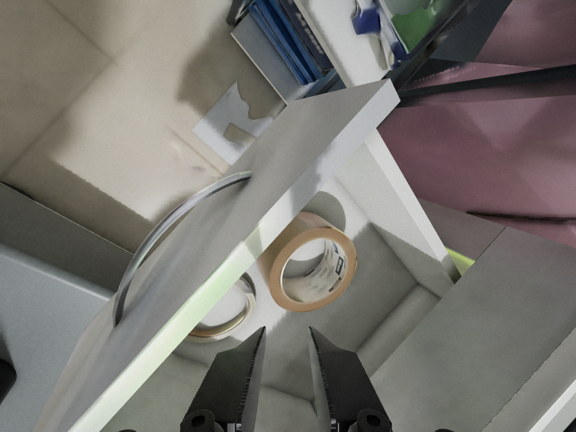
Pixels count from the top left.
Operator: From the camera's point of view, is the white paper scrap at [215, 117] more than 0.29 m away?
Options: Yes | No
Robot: Yes
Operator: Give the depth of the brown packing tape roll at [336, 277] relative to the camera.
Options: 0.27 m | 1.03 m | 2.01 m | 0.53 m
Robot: 0.27 m
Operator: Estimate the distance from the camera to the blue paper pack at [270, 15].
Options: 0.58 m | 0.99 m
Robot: 0.58 m
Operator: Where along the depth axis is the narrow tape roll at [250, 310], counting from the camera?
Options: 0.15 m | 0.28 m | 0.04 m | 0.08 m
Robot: 0.28 m
